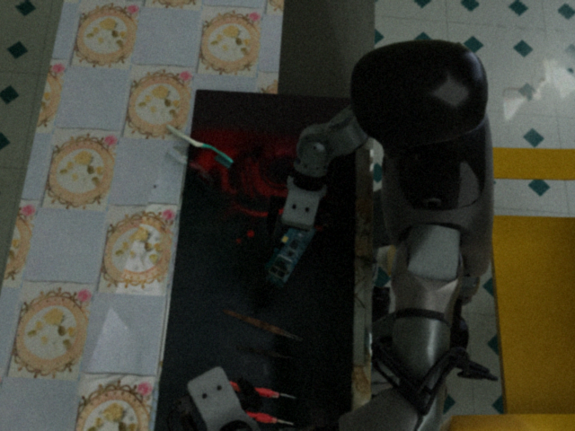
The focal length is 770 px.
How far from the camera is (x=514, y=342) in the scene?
5.041 ft

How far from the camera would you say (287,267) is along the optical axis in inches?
50.83

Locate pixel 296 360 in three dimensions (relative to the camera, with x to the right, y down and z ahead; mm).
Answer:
(15, 232, 1230)

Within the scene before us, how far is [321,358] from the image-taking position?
48.50 inches

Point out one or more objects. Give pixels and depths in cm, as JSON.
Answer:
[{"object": "blue circuit board", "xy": [286, 257], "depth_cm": 129.8}, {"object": "brown tweezers", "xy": [256, 323], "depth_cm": 125.0}]

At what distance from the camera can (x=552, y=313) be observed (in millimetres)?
1561

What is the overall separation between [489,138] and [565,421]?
598mm

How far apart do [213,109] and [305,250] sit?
1.063 feet

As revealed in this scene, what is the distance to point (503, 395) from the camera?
151.1 centimetres

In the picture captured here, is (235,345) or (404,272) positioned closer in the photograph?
(404,272)

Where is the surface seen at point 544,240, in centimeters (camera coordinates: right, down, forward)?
(54.7, 5.3, 162.6)

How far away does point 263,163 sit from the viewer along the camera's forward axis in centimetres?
137.1

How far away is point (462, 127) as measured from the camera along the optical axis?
774 mm

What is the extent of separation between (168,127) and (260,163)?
179 mm

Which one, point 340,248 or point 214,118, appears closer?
point 340,248

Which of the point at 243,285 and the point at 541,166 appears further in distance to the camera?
the point at 541,166

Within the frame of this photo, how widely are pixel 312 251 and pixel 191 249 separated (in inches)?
8.03

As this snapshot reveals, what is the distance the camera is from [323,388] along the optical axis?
1.213 metres
